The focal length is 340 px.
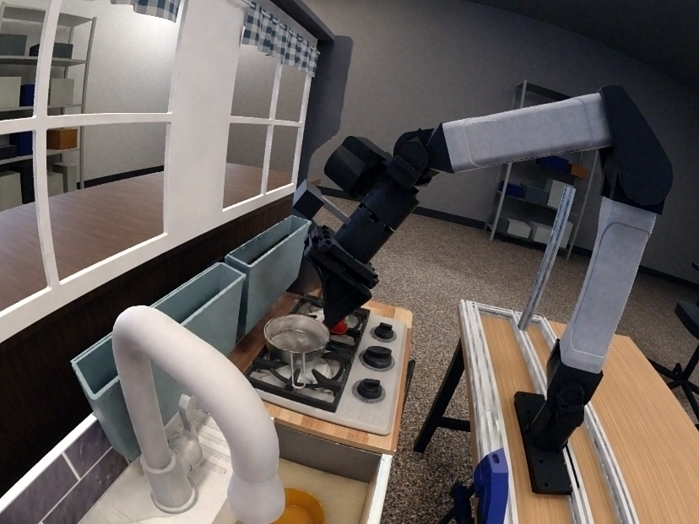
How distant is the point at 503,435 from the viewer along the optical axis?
398mm

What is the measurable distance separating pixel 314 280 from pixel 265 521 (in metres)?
0.56

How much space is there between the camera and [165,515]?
0.792ft

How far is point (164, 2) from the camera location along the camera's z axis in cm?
19.9

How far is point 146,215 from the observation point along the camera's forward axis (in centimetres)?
58.7

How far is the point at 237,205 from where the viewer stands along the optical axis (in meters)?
0.43

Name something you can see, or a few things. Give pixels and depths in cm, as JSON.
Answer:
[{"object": "tap lever", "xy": [186, 446], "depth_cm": 27.3}, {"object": "tap spout", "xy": [247, 447], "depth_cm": 13.8}, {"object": "silver metal pot", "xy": [297, 336], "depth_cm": 52.7}]

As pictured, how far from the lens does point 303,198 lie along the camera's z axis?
0.36 m

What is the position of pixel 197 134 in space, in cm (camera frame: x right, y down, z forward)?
(-15.1, -12.7, 30.4)

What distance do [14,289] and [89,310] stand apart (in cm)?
11.0

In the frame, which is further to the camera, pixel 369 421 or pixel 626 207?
pixel 369 421

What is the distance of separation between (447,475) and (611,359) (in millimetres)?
585

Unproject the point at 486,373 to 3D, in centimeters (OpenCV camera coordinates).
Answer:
(23.2, 18.9, 52.9)

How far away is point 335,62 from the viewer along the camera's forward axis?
0.54m

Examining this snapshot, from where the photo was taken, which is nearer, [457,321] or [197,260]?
[197,260]

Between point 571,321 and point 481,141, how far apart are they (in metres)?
0.24

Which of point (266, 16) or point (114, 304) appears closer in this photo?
point (266, 16)

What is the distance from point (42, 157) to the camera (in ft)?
0.47
